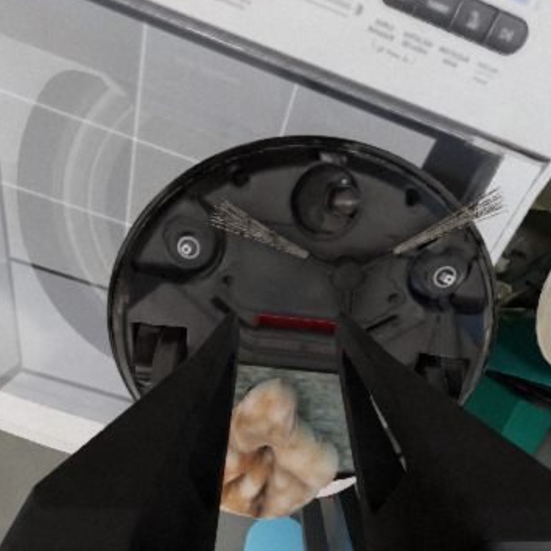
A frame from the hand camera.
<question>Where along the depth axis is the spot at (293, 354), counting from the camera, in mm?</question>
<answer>204</answer>
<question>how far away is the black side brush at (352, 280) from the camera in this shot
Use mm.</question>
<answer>176</answer>
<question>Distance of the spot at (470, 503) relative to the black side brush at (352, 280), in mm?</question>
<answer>140</answer>
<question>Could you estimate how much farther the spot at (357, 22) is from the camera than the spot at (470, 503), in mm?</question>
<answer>156</answer>
